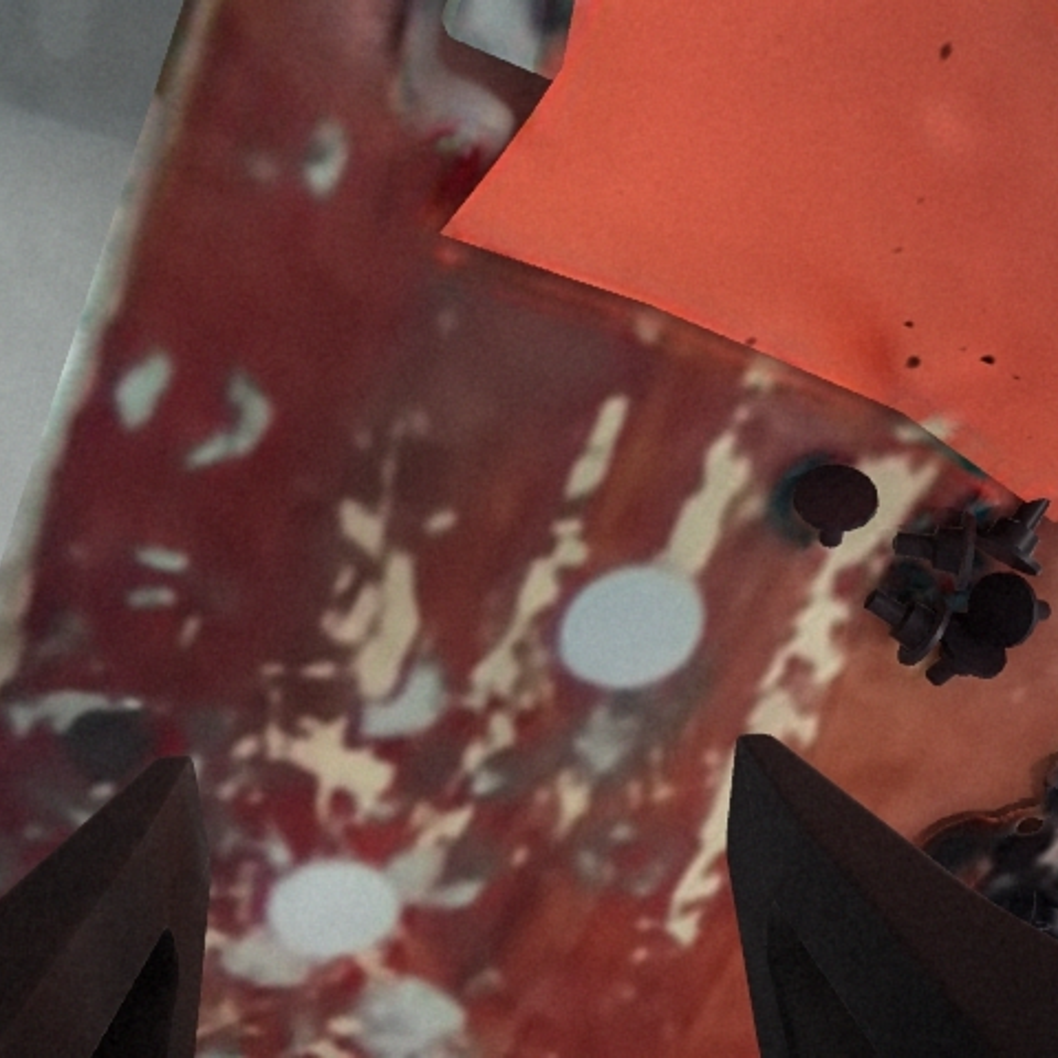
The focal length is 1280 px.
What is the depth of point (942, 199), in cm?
18.1
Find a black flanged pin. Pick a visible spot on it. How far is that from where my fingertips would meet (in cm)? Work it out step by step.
Where the fingertips would meet: pixel (467, 798), depth ≈ 11.5 cm
Black flanged pin: pixel (959, 545), depth ≈ 22.4 cm
Forward = object depth - fingertip depth = 22.4 - 11.5 = 10.9 cm
Right of the fingertips ≈ 8.4 cm
Down from the fingertips ≈ -2.1 cm
Straight-line distance = √(forward² + right² + down²) = √(10.9² + 8.4² + (-2.1)²) = 13.9 cm
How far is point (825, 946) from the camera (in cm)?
8.8
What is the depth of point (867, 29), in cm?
16.8
